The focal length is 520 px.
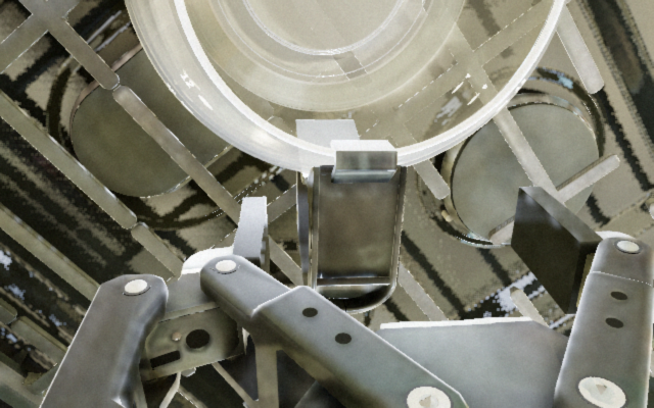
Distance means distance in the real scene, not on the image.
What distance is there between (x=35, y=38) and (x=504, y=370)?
0.259 meters

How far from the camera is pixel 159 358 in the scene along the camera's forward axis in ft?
0.365

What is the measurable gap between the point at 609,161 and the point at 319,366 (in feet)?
0.942

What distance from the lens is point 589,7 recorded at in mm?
332

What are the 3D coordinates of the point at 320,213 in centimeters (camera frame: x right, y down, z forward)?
(-0.2, 0.3, 15.7)

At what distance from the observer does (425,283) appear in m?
0.411

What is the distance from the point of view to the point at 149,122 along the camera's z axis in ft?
0.899

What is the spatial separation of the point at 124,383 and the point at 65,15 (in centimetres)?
22.9

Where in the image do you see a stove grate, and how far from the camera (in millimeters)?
(17, 42), 252 millimeters

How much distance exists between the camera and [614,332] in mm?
87

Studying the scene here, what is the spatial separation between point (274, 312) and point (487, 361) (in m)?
0.038

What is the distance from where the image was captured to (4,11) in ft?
0.989

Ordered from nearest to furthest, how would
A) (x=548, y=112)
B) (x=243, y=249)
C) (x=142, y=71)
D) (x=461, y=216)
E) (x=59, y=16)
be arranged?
(x=243, y=249) → (x=59, y=16) → (x=142, y=71) → (x=548, y=112) → (x=461, y=216)

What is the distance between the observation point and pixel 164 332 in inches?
4.30

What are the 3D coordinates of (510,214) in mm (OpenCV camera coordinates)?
(126, 7, 360)

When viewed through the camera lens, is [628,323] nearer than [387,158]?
Yes

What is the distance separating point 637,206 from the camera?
1.306 ft

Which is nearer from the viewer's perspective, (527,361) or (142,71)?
(527,361)
